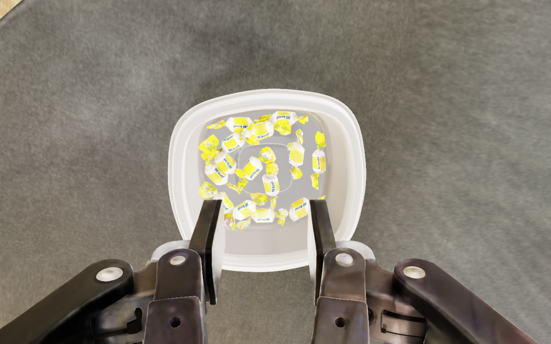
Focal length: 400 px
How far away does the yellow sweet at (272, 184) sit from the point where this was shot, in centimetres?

41.0 centimetres

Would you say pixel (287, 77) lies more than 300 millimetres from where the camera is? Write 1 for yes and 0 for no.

1

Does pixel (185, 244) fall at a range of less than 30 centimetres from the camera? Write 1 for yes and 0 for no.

1

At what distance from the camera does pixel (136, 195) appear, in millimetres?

415 millimetres

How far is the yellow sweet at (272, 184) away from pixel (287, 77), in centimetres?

10.8 centimetres

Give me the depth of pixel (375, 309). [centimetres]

11.0 centimetres

